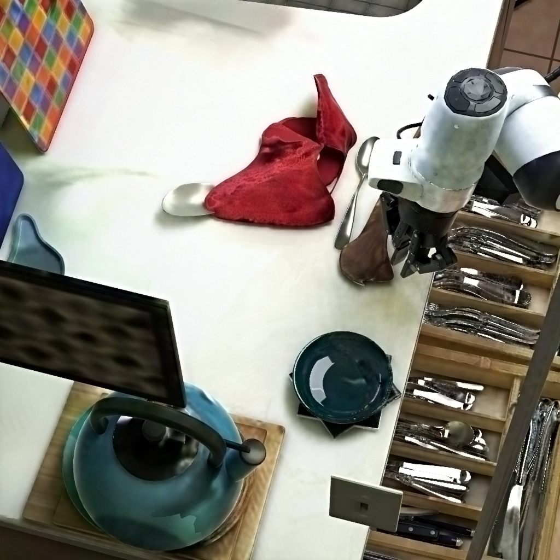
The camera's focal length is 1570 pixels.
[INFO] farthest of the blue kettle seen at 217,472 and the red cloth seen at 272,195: the red cloth
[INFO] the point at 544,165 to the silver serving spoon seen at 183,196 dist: 0.57 m
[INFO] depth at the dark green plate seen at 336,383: 2.02 m
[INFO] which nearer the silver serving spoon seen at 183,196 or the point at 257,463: the point at 257,463
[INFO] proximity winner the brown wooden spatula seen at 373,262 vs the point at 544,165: the point at 544,165
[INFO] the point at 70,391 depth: 2.03 m
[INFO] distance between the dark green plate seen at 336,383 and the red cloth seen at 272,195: 0.28 m
